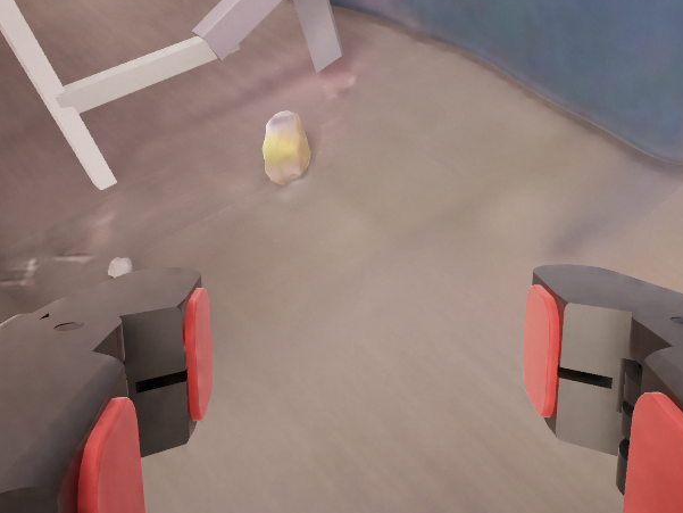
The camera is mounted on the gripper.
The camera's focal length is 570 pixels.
Input: Quick one: how much further out is the spot at pixel (280,149) than the spot at pixel (289,418), in millimeters?
Output: around 228 mm
Input: Quick one: how much further out is the spot at pixel (125,134) than the spot at pixel (164,502), in millimeters?
Output: around 405 mm
Input: I'd like the distance from the camera to the spot at pixel (522,13). Measure in millimeters.
Output: around 962 mm
Input: Depth reading at the spot at pixel (589,405), in millimeters?
Output: around 145 mm
Input: Tell me how far into the scene the spot at pixel (139,267) sits, measured from the camera. Measure in millimeters.
Output: around 850 mm
Input: Q: distance between the spot at pixel (280,149) and the spot at pixel (589,405), in millimeters?
Output: around 826 mm
Input: What distance separates the spot at pixel (139,267) from the spot at pixel (289,418), in millimeters?
Output: around 334 mm
